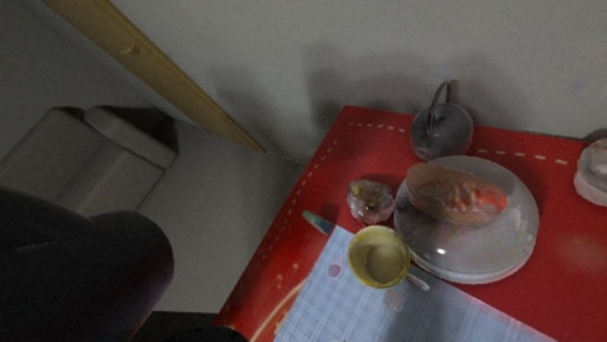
Is it the point at (590, 52) or the point at (364, 116) that's farther from the camera? Answer in JSON. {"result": "point at (364, 116)"}
Can you measure the small dark grey kettle at pixel (446, 133) to the small translucent block at pixel (390, 301)? Measure in millimetres. Answer in JSON. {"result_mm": 329}
Estimate the distance from the camera to the mug at pixel (379, 268). Measure in millimetres. Answer in JSON. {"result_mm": 479}
Does the lidded container at pixel (496, 277) appear closer to the camera than the small translucent block at pixel (390, 301) in this picture? Answer in JSON. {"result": true}
How far away from the viewer does the small dark grey kettle at pixel (446, 133) sit? Measure in millimetres. Answer in JSON. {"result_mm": 468}
which of the point at (270, 190) and the plastic bag at pixel (372, 195) does the camera see from farther away
Answer in JSON. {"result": "point at (270, 190)"}
